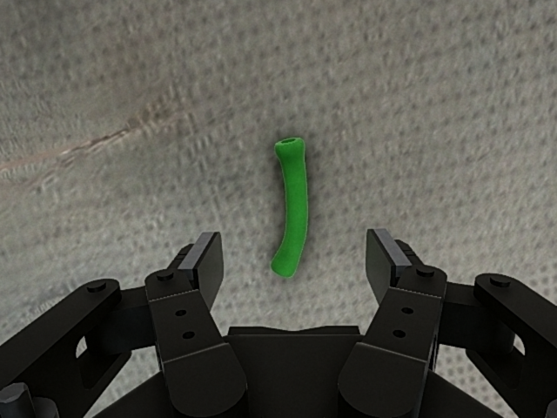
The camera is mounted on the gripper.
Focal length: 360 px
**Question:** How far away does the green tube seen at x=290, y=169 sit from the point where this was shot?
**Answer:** 19.4 cm

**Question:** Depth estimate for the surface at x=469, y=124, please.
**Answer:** 19.7 cm

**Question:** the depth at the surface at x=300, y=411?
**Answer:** 6.3 cm

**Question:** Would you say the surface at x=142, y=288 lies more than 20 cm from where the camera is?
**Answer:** No

